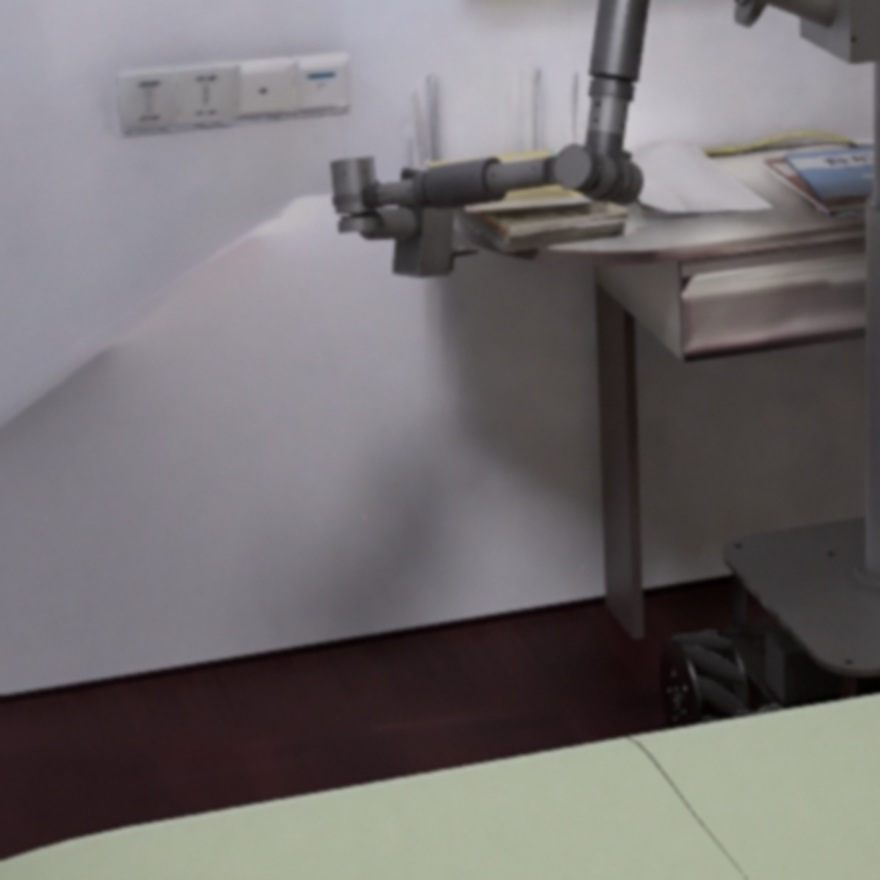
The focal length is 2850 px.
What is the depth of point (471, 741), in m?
4.256
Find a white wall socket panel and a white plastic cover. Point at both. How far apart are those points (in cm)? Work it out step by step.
White wall socket panel: pixel (279, 77), depth ≈ 429.0 cm
White plastic cover: pixel (687, 181), depth ≈ 437.2 cm
Offset in the image plane ≈ 63.4 cm
Depth offset = 437.2 - 429.0 = 8.2 cm
Distance = √(offset in the image plane² + depth offset²) = √(63.4² + 8.2²) = 63.9 cm
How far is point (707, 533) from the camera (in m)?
4.747
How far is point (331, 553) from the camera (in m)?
4.534
